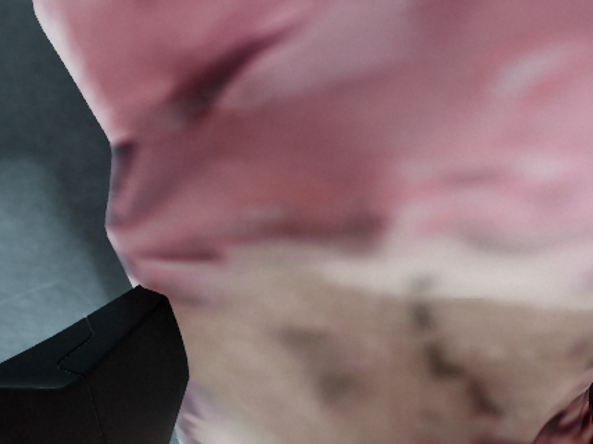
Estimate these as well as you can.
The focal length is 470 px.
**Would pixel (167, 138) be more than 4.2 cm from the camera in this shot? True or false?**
true

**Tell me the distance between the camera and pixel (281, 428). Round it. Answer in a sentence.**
Its depth is about 7 cm.

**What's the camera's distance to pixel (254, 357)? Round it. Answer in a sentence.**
It's 8 cm away.

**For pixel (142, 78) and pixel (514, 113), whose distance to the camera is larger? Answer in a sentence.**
Pixel (142, 78) is more distant.

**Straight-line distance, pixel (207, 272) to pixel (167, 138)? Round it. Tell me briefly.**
roughly 2 cm

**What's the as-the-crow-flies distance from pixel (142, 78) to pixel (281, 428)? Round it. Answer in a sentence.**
They're about 6 cm apart.

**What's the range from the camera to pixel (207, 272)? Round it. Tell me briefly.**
Around 7 cm.

